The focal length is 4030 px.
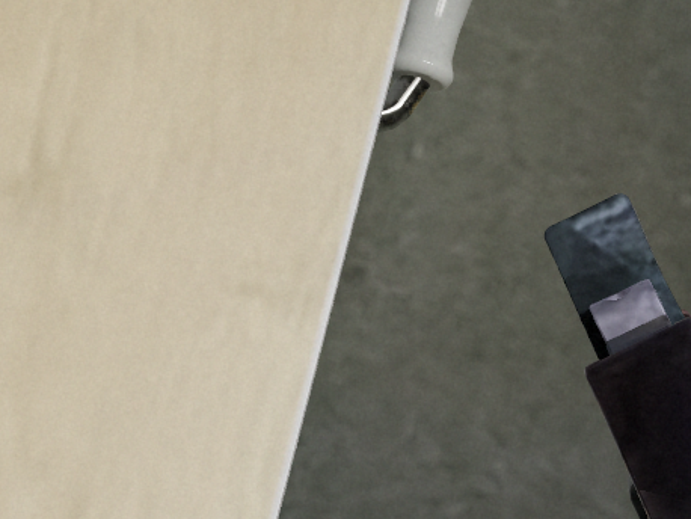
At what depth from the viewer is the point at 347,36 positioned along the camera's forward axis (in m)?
0.917

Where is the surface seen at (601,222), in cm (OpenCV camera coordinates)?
(5.9, -0.9, 93.2)

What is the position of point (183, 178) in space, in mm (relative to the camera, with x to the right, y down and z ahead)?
(-36, -18, 904)

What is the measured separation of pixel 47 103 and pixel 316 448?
35.66 inches

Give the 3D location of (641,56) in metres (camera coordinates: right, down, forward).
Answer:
(0.138, -0.094, 1.870)

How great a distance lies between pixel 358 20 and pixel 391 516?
89.4 cm

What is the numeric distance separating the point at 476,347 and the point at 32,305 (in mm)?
939

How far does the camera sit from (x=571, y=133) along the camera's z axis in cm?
185.6

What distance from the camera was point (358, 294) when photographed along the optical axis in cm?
182.6

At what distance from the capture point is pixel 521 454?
1809 mm

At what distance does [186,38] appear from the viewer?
91.4 centimetres

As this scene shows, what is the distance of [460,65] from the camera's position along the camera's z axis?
1863 millimetres

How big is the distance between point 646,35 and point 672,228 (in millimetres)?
95

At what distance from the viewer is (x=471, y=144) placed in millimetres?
1851

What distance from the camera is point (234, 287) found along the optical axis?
897 mm

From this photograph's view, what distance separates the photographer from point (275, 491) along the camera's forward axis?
884 mm
